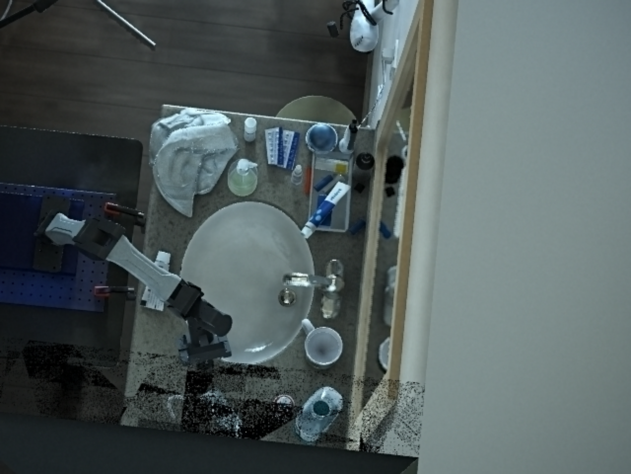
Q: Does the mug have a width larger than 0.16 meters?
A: No.
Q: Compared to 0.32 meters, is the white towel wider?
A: No.
